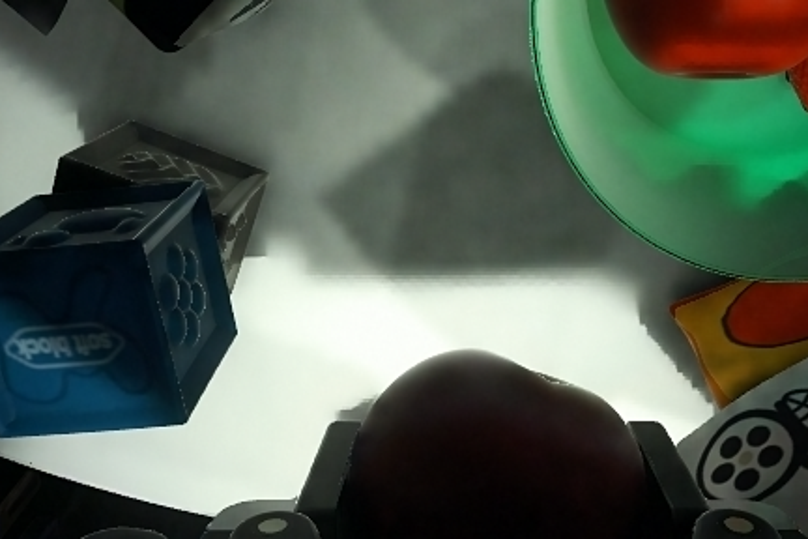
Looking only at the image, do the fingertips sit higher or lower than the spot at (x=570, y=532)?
The fingertips are higher in the image.
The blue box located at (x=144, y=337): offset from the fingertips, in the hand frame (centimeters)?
9.0cm to the left, 0.8cm up and 5.4cm forward to reach the blue box located at (x=144, y=337).
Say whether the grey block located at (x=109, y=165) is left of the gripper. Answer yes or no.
yes
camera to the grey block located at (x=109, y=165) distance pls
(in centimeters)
Depth: 26.4cm.
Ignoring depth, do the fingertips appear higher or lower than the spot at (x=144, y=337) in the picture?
The fingertips are lower in the picture.
